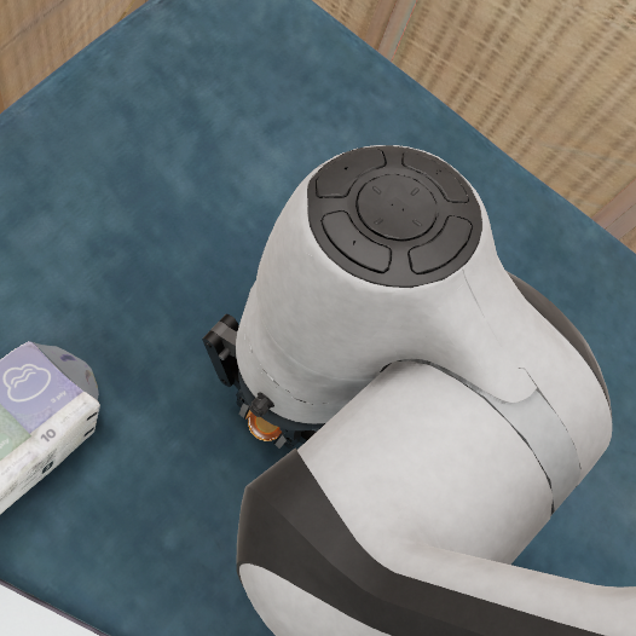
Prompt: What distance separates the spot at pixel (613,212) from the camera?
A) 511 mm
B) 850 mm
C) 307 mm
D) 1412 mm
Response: D

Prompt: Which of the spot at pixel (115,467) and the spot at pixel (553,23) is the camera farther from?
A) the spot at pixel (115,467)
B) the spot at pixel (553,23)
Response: B

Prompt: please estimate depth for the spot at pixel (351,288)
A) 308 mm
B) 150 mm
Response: A

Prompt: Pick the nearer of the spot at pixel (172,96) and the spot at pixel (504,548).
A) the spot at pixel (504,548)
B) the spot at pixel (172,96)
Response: A

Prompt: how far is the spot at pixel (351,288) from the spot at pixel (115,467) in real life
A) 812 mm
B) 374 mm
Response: B

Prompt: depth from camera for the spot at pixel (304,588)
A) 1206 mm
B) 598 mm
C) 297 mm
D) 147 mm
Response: C

